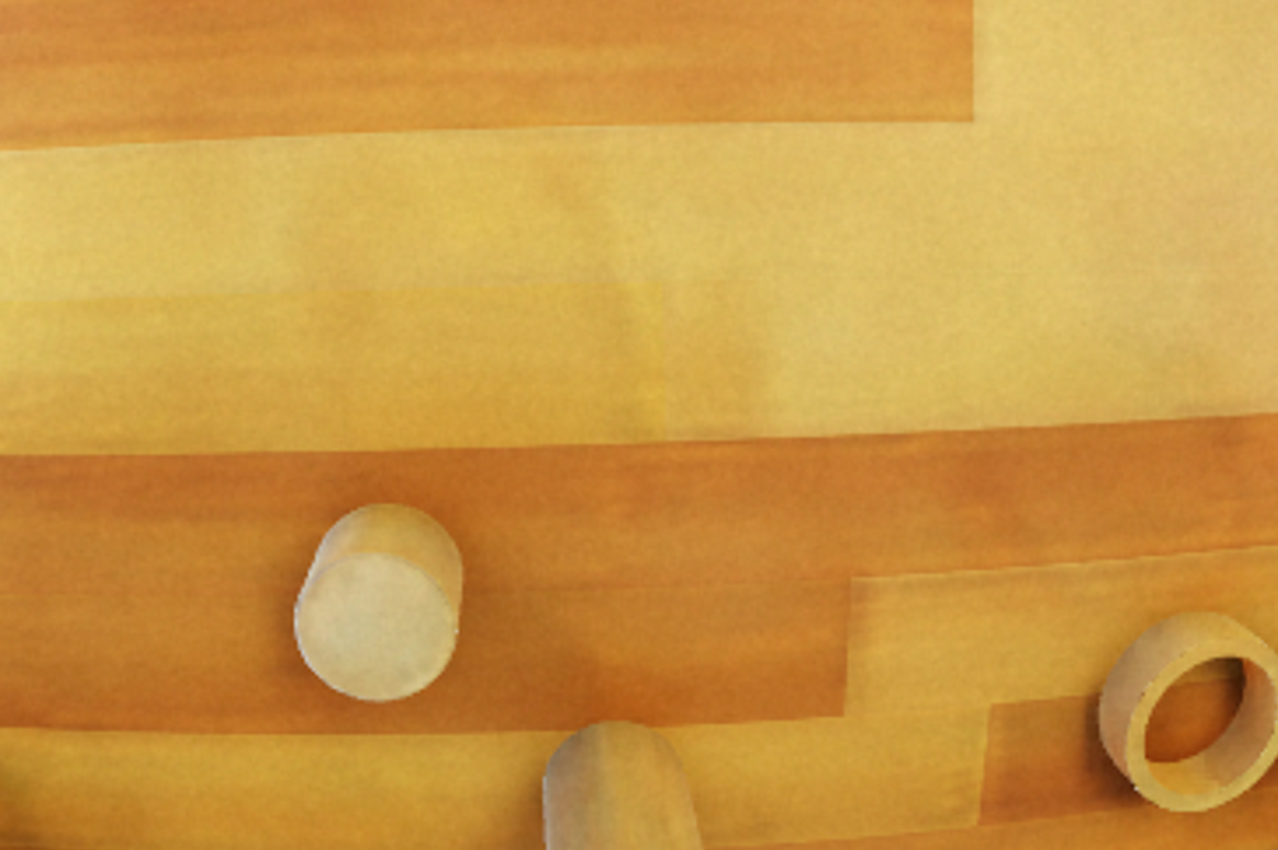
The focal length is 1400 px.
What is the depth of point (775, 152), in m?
0.254
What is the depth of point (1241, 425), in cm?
26.4
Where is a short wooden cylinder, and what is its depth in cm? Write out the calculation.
Pixel: (411, 568)
Opposite edges: (297, 601), (457, 601)
Apparent size = 457 - 297 = 160 px
Real size ≈ 2.8 cm
Depth = focal length · real size / apparent size = 1400 · 2.8 / 160 = 24.5 cm
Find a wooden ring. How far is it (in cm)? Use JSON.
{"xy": [1192, 792], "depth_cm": 26.2}
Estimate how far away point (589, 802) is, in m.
0.242
